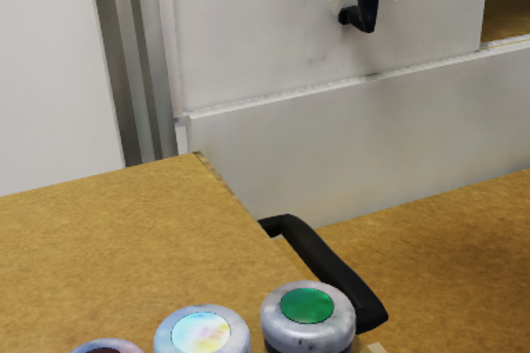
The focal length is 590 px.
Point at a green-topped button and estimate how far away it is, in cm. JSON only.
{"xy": [309, 341], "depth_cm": 42.8}
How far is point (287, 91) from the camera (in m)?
0.873
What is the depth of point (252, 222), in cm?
63.6
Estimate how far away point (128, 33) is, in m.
0.735
